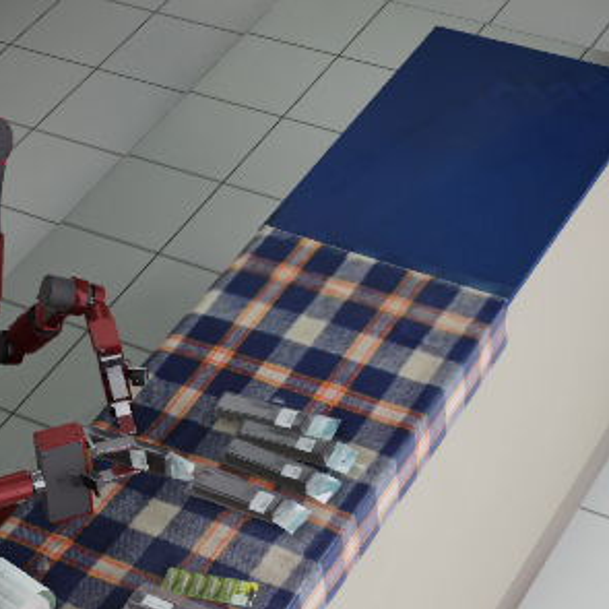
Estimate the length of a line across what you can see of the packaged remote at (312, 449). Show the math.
Real span ≈ 21.2 cm
Endpoints: (237, 429), (354, 461)
Span in pixels = √((354 - 237)² + (461 - 429)²) = 121 px
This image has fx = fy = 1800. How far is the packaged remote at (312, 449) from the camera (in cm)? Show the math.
Distance = focal length · real span / span in pixels = 1800 · 21.2 / 121 = 315.4 cm
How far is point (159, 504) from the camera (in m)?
2.980
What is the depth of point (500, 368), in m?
3.388
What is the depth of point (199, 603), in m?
2.822
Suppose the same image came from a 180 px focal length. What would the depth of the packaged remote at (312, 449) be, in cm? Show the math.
Distance = focal length · real span / span in pixels = 180 · 21.2 / 121 = 31.5 cm
